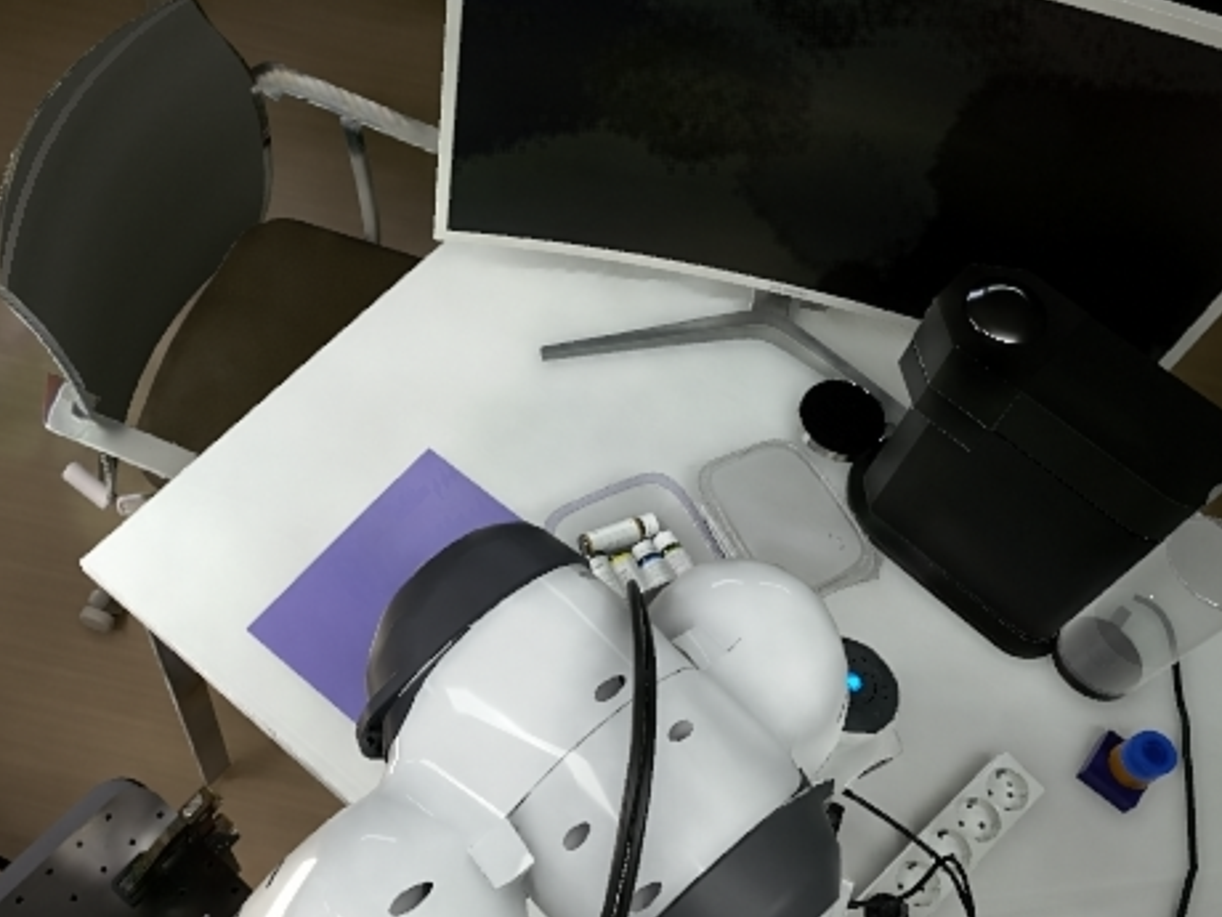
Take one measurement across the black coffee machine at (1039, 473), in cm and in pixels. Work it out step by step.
Physical size ≈ 23.3 cm
Endpoints: (911, 404), (1163, 540)
Apparent size = √((1163 - 911)² + (540 - 404)²) = 286 px
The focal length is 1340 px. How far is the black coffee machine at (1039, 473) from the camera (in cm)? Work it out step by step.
Distance = focal length × physical size / apparent size = 1340 × 23.3 / 286 = 109.2 cm
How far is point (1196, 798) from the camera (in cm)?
124.0
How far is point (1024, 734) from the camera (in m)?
1.255
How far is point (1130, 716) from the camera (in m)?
1.275
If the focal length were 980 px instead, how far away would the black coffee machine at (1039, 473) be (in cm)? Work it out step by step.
Distance = focal length × physical size / apparent size = 980 × 23.3 / 286 = 79.8 cm
